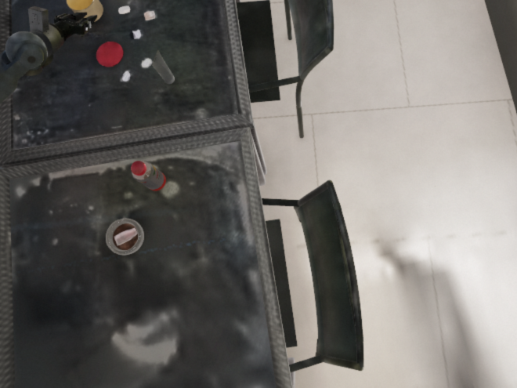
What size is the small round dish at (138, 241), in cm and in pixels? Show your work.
True span ≈ 10.6 cm
Opposite edges: (111, 250), (138, 223)
Span in pixels = sqrt((138 - 111)^2 + (250 - 223)^2) = 38 px
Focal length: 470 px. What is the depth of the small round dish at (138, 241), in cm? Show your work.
Depth = focal length * true span / span in pixels = 470 * 10.6 / 38 = 131.1 cm
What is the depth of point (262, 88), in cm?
156.8
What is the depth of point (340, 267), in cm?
130.9
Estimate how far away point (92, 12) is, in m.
1.54
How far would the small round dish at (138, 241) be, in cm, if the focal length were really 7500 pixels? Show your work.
Depth = focal length * true span / span in pixels = 7500 * 10.6 / 38 = 2092.1 cm
